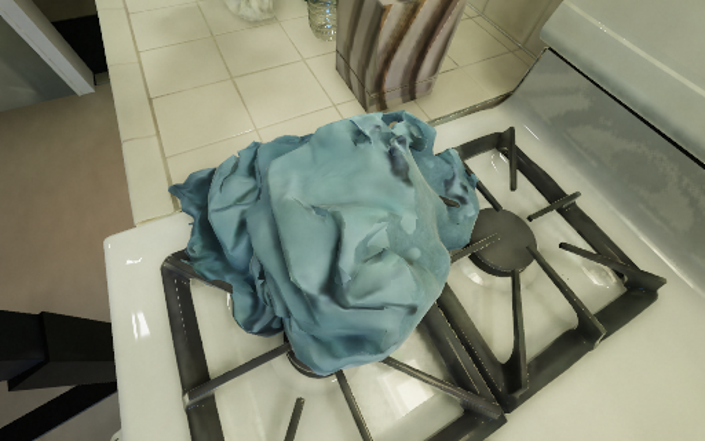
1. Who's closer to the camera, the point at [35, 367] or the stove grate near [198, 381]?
The stove grate near [198, 381]
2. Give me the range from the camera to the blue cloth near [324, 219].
19.3 cm
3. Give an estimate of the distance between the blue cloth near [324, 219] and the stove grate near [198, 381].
17.0 cm
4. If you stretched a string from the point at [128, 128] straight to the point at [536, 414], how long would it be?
52.9 cm
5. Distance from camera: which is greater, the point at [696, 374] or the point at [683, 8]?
The point at [696, 374]
